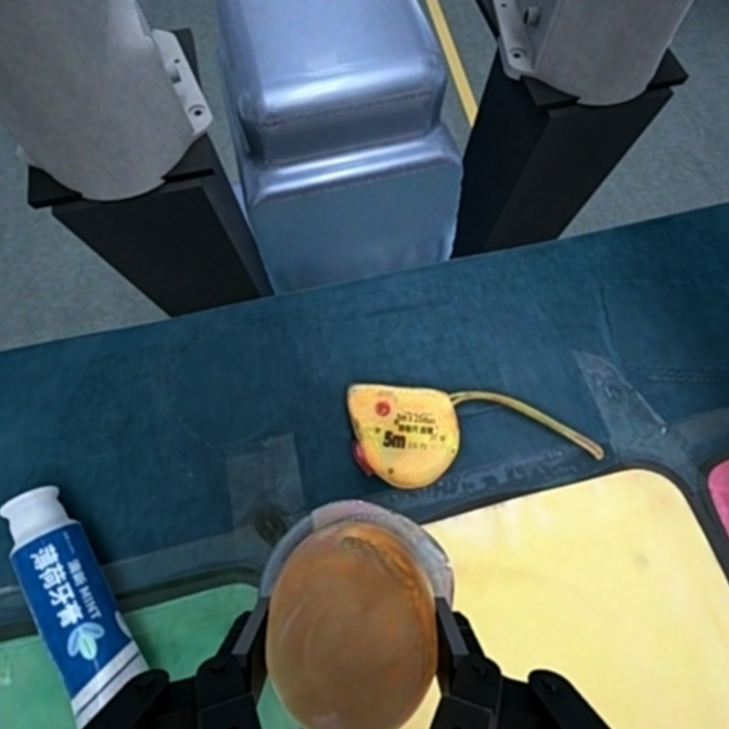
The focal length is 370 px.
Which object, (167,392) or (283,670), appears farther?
(167,392)

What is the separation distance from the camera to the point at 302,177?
0.412 m

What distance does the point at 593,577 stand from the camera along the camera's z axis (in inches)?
9.76

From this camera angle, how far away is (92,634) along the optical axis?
0.686 ft

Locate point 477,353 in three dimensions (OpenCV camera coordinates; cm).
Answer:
(9.2, -0.9, 30.1)

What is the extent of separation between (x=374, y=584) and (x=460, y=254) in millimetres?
648

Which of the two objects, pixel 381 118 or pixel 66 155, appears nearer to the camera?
pixel 66 155

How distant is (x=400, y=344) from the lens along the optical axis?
0.303 m

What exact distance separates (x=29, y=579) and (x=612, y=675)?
0.360 meters

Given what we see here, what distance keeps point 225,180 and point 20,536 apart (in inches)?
17.35

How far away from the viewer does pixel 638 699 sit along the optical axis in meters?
0.228

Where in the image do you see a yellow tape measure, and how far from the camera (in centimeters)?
(411, 439), 25.2 centimeters

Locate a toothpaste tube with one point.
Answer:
(46,563)

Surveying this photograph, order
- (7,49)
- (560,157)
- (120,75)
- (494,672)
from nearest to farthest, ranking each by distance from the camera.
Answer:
(494,672) < (7,49) < (120,75) < (560,157)

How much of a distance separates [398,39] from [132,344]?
0.388m

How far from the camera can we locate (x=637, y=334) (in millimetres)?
307

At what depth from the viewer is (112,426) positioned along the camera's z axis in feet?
0.918

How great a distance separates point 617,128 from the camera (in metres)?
0.422

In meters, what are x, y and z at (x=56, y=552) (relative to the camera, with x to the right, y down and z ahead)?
(-0.188, 0.115, 0.220)
